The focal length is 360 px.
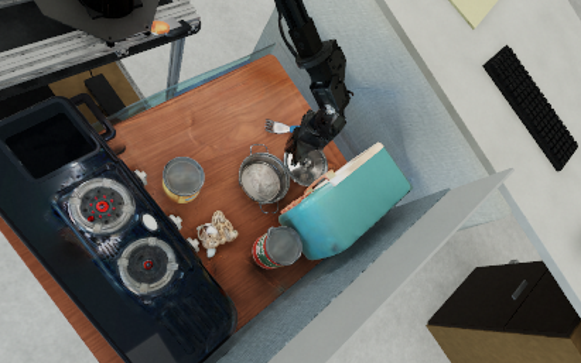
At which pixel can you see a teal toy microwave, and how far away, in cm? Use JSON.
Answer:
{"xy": [321, 215], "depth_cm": 55.9}

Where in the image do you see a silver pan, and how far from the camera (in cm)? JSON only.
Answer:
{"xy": [270, 171], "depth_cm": 71.5}

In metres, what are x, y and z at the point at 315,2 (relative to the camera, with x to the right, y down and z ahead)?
(0.051, -0.364, 0.797)

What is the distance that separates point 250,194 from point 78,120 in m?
0.302

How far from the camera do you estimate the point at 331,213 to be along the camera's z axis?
561 mm

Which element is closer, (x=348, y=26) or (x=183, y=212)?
(x=183, y=212)

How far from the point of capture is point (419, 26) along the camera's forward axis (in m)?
0.962

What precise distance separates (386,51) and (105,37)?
0.526 metres

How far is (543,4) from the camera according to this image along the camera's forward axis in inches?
47.97

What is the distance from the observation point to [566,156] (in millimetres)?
1013

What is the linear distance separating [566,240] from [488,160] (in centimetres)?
31.3

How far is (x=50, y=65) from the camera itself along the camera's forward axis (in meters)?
0.572

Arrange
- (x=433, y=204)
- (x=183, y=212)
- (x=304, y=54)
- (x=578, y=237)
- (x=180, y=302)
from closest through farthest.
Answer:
(x=304, y=54) < (x=180, y=302) < (x=433, y=204) < (x=183, y=212) < (x=578, y=237)

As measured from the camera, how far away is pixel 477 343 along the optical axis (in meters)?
1.340

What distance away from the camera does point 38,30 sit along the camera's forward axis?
0.620 metres

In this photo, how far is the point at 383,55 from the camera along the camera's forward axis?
785 millimetres

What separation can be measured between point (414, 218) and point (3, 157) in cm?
62.0

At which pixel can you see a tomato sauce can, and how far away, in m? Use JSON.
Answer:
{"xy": [277, 246], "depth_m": 0.596}

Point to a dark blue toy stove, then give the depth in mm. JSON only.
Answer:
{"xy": [41, 202], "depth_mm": 516}

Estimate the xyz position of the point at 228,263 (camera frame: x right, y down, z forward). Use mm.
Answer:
(-113, 149, 630)

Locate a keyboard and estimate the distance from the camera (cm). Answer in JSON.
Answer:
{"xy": [550, 123], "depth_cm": 102.6}

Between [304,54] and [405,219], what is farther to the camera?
[405,219]
